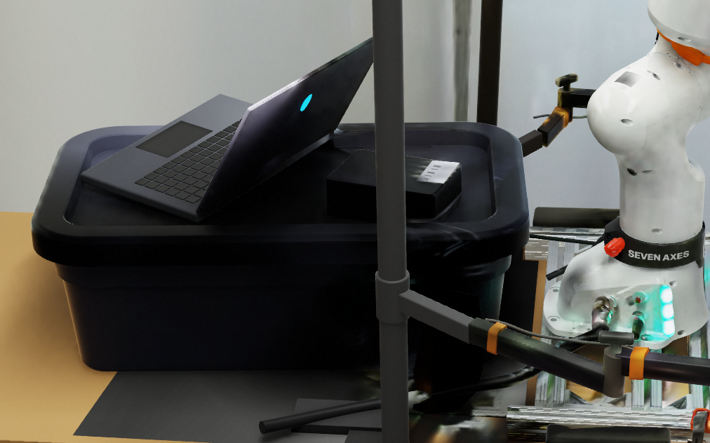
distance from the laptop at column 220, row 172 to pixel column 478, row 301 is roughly 0.4m
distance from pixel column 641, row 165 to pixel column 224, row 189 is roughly 0.6m
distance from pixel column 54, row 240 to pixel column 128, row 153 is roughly 0.3m
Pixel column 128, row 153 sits 3.0m from the camera.
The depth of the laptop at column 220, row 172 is 2.8m.
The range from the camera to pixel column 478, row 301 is 2.7m.
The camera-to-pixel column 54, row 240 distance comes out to 2.8m.
